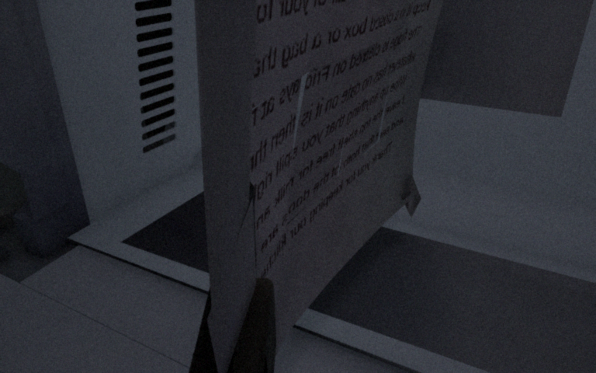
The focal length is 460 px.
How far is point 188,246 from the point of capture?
43.7 centimetres

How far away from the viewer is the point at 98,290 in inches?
15.49

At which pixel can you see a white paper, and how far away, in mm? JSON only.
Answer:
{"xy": [237, 172], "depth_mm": 72}

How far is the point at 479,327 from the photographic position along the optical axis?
13.35 inches

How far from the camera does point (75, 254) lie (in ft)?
1.433

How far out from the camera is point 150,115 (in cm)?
51.1

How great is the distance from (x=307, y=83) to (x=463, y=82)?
320mm

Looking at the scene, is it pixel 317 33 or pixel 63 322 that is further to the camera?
pixel 63 322

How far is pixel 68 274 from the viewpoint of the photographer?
411 mm

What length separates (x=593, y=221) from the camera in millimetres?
414

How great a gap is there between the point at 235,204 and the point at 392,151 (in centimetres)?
24.1

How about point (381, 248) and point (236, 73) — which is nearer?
point (236, 73)

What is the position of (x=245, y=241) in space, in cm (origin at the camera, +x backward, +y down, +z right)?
(-8.5, 1.0, -1.0)

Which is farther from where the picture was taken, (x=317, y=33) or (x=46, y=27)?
(x=46, y=27)

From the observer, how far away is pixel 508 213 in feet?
1.448

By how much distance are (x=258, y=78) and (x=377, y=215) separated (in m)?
0.197

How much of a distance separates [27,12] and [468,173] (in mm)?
415

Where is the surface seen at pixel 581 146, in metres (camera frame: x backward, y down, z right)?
(-0.408, -0.035, 0.249)
